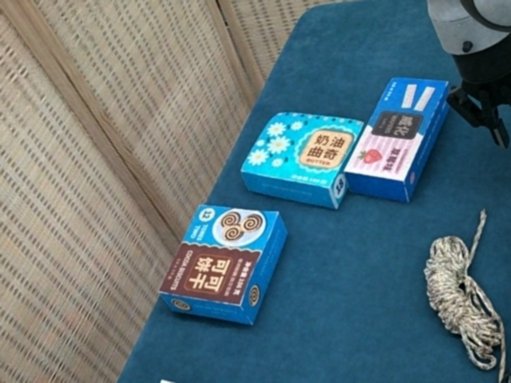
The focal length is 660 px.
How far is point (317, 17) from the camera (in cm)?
135.0
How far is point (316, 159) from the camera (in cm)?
101.8
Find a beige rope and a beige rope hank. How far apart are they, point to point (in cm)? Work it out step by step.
Beige rope: at (469, 281), depth: about 85.3 cm
Beige rope hank: at (479, 324), depth: about 79.2 cm
Gap in the image plane: about 4.4 cm
Depth gap = 85.3 - 79.2 = 6.1 cm
Straight-line distance = sqrt(gap in the image plane^2 + depth gap^2) = sqrt(4.4^2 + 6.1^2) = 7.5 cm
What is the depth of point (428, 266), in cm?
85.8
